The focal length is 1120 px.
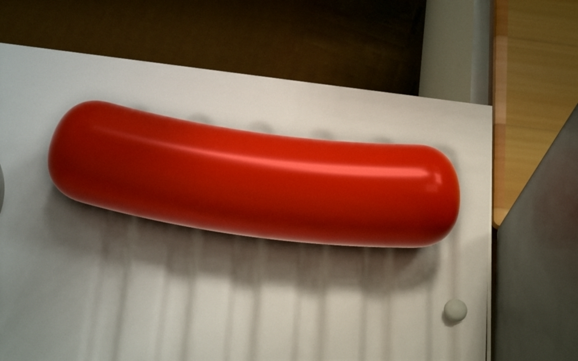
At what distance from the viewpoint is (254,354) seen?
29.7 centimetres

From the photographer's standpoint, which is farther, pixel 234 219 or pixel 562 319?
pixel 234 219

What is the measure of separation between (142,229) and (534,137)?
118mm

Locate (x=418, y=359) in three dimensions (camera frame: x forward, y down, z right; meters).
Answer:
(0.299, 0.048, 0.034)

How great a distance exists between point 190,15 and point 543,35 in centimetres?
18.7

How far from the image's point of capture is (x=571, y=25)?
0.35 meters

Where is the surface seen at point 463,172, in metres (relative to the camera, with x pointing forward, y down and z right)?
(0.325, -0.002, 0.050)

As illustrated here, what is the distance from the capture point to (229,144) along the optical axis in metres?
0.29

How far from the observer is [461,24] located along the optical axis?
0.39 metres

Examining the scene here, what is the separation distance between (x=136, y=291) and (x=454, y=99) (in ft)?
0.45

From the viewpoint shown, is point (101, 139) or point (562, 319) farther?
point (101, 139)

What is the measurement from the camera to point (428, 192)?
0.952 ft

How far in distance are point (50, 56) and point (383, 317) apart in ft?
0.41

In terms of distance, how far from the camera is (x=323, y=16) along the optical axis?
49.1 cm

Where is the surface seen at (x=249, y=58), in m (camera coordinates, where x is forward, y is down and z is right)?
(0.483, -0.052, -0.017)

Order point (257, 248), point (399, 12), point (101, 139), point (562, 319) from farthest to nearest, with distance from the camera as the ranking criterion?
1. point (399, 12)
2. point (257, 248)
3. point (101, 139)
4. point (562, 319)

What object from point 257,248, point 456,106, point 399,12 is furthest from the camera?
point 399,12

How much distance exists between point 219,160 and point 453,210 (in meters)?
0.06

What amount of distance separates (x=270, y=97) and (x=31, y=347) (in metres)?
0.10

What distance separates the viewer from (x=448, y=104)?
335 millimetres

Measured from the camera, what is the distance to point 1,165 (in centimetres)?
31.6

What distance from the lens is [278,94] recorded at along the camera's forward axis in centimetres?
33.2

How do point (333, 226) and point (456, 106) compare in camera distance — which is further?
point (456, 106)
